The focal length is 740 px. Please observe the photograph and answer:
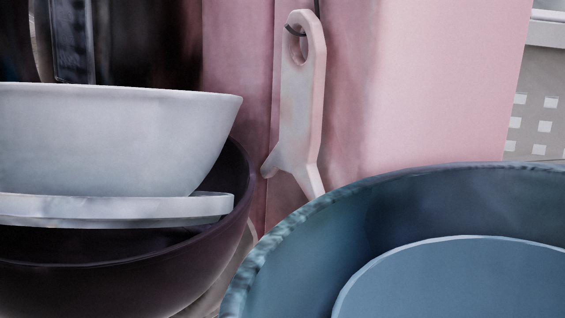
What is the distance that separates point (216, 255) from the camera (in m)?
0.355

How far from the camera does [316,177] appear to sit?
1.167 ft

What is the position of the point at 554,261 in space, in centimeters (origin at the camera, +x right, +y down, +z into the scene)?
(11.8, 4.5, 32.1)

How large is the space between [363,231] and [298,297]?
1.85 inches

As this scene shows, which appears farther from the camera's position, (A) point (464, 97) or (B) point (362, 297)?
(A) point (464, 97)

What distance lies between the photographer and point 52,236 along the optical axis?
435 millimetres

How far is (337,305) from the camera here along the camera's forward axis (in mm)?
279

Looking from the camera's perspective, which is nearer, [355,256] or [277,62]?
[355,256]

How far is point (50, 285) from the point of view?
12.48 inches

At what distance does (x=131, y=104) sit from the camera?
1.054 feet

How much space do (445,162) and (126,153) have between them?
0.489 ft

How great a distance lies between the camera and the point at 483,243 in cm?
32.6

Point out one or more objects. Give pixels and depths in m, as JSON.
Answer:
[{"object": "peeler", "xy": [304, 98], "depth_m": 0.346}, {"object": "round lid", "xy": [206, 202], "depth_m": 0.340}]

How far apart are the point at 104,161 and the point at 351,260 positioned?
0.117 meters

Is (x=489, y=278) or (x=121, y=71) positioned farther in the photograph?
(x=121, y=71)

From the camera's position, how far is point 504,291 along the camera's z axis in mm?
331

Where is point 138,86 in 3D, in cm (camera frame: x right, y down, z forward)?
(-9.8, -4.9, 50.4)
